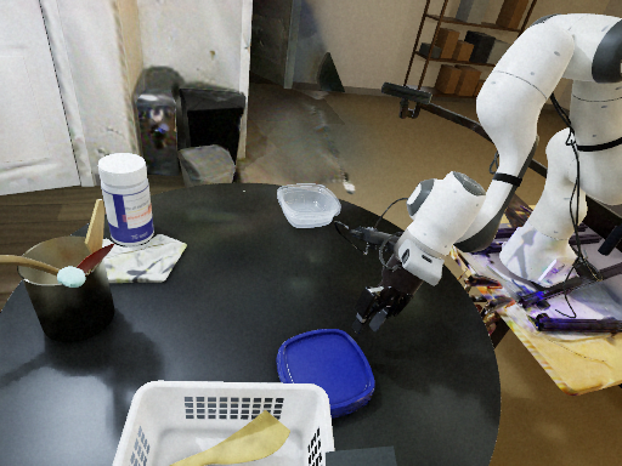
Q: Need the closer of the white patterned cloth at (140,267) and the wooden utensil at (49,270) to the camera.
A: the wooden utensil
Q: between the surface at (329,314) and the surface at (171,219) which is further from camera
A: the surface at (171,219)
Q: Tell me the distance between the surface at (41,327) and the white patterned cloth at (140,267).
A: 23.0 cm
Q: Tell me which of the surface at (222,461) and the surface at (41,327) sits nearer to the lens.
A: the surface at (222,461)
